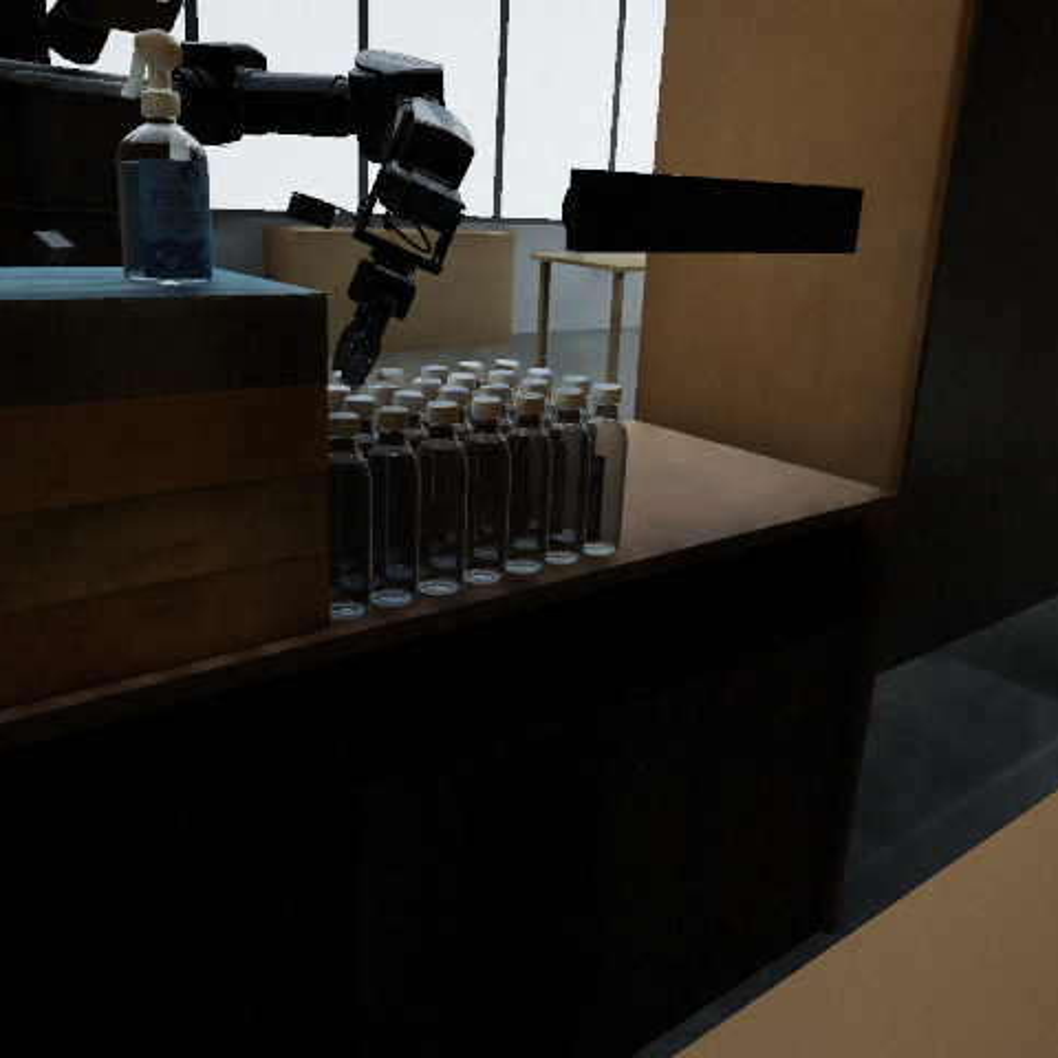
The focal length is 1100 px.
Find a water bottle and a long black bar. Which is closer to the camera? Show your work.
Water bottle: at (391, 492), depth: about 109.2 cm
Long black bar: at (655, 212), depth: about 121.1 cm
Compare the depths: 109.2 < 121.1
Closer to the camera: water bottle
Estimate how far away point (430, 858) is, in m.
1.348
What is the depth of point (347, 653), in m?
1.074
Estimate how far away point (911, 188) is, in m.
1.605
